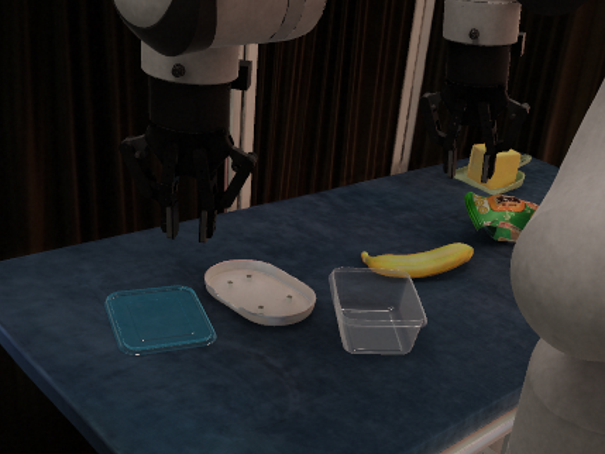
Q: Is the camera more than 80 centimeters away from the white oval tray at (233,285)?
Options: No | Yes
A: Yes
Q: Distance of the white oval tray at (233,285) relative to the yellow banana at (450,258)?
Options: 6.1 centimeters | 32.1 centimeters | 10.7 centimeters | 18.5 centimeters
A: 32.1 centimeters
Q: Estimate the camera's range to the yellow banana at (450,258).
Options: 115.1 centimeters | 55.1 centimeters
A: 115.1 centimeters
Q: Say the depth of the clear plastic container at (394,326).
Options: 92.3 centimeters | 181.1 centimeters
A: 92.3 centimeters
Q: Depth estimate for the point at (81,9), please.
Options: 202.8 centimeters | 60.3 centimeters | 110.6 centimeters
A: 110.6 centimeters
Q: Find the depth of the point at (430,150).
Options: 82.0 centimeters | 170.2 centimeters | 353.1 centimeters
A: 170.2 centimeters
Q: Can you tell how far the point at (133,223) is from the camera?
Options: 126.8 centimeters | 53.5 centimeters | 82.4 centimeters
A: 126.8 centimeters
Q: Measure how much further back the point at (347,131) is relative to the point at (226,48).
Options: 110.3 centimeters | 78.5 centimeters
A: 78.5 centimeters
